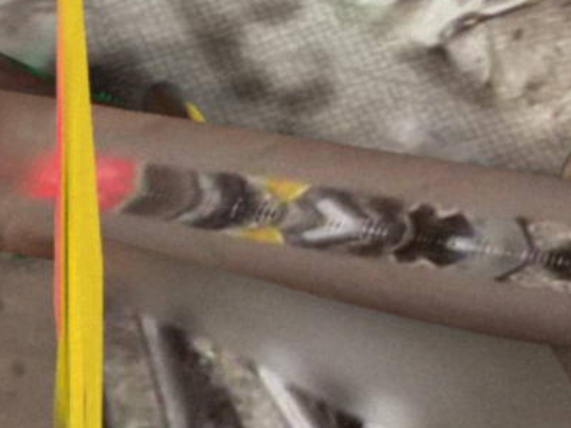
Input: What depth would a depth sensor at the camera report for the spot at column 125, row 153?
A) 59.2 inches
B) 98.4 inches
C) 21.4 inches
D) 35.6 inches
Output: D
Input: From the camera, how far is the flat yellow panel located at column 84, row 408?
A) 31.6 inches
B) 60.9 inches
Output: A
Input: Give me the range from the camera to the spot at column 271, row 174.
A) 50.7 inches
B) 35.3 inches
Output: B
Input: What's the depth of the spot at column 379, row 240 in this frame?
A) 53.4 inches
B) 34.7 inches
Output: B
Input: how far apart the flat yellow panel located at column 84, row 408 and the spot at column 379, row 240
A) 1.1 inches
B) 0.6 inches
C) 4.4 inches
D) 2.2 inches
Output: C
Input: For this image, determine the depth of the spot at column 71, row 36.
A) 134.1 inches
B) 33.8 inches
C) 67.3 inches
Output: B
